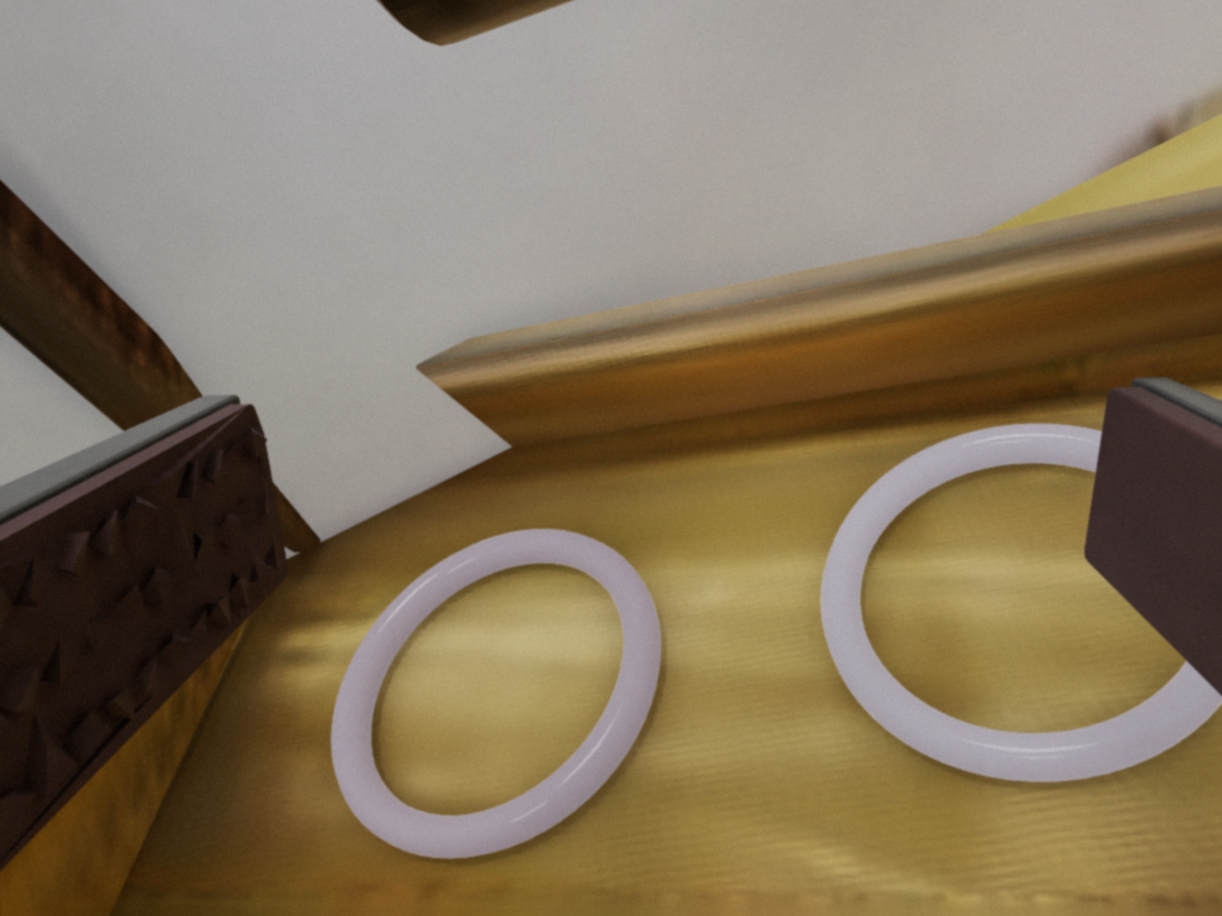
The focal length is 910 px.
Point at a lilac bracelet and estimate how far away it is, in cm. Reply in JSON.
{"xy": [361, 798], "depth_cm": 17.2}
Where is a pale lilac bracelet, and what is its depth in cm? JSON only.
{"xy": [962, 458], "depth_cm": 17.9}
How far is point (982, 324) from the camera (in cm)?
18.9
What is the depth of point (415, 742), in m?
0.187
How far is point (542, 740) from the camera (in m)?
0.177
